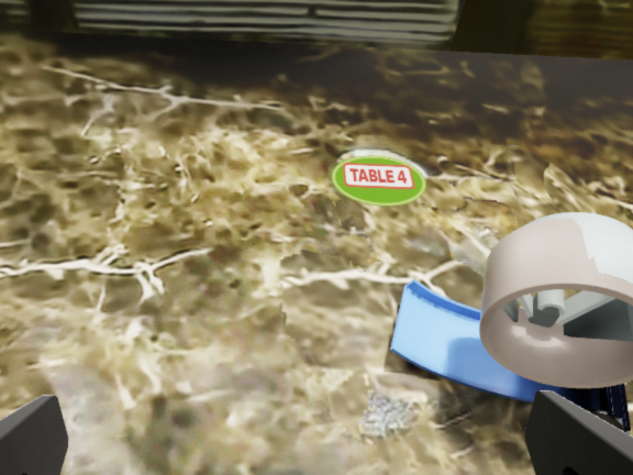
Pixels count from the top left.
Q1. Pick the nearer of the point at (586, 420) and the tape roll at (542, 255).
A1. The point at (586, 420).

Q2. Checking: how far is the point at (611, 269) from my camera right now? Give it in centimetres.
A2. 22.9 centimetres.

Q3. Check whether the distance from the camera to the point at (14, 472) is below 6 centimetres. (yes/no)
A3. No.

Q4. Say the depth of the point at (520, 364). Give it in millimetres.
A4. 282 millimetres.

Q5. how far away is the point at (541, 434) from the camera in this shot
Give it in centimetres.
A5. 10.4 centimetres.

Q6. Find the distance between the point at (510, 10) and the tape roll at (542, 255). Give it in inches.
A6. 26.9 inches.

